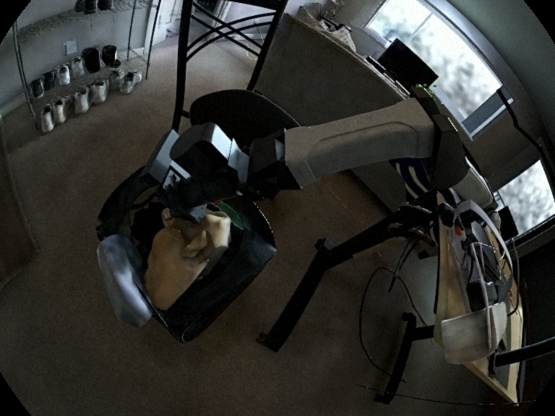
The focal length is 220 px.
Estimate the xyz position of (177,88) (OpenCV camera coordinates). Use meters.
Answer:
(-0.356, -0.425, 0.655)

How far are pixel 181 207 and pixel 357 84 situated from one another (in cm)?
121.0

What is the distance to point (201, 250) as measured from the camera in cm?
40.4

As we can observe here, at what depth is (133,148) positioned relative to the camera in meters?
1.02

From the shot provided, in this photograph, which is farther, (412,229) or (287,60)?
(287,60)

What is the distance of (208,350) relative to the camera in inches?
29.77

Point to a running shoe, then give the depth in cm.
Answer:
(131, 78), 111.2 cm

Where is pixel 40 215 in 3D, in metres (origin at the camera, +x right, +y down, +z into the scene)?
(-1.132, 0.036, 0.626)

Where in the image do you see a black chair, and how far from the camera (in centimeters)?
(253, 123), 78.6 centimeters

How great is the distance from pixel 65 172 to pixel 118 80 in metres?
0.79

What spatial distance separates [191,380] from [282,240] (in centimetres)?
81.8

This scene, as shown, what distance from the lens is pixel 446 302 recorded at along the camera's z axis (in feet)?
0.87

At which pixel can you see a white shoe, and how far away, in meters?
(50, 123), 0.760 meters

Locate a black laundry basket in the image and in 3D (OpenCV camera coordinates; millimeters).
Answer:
[260,249], at (-37, 92, 484)

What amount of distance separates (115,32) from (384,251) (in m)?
2.73

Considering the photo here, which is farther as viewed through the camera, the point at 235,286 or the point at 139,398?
the point at 139,398

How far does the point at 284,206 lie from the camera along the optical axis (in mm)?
1284

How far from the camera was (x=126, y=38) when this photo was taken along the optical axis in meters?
1.16

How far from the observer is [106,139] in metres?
0.96

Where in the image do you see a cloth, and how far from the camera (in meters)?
(112, 259), 0.306 meters

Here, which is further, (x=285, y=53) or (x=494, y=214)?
(x=285, y=53)

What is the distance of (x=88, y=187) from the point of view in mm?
815
